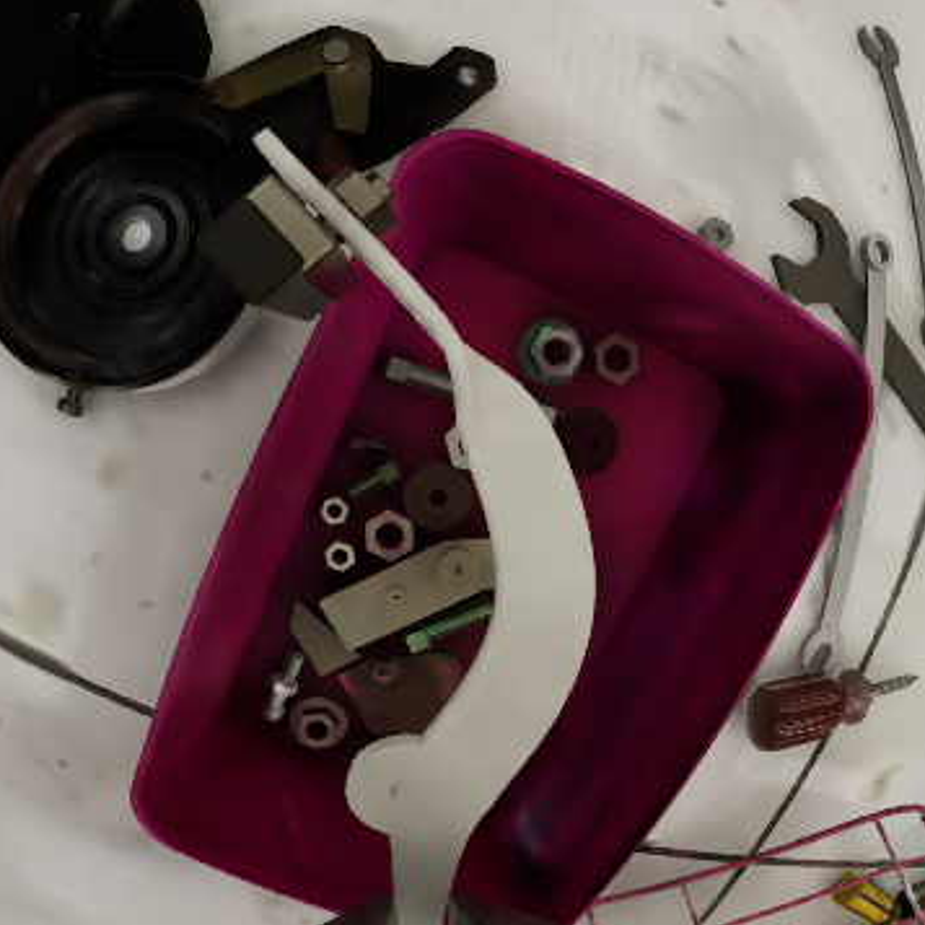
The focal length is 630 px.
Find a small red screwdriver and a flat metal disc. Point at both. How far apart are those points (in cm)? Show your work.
Small red screwdriver: pixel (796, 719), depth ≈ 18.8 cm
Flat metal disc: pixel (462, 498), depth ≈ 20.1 cm
Gap in the image plane ≈ 15.4 cm
Depth gap = 20.1 - 18.8 = 1.3 cm
Total distance = sqrt(gap in the image plane^2 + depth gap^2) = sqrt(15.4^2 + 1.3^2) = 15.5 cm
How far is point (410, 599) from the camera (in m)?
0.196
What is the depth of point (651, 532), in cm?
20.4
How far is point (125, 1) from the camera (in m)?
0.142
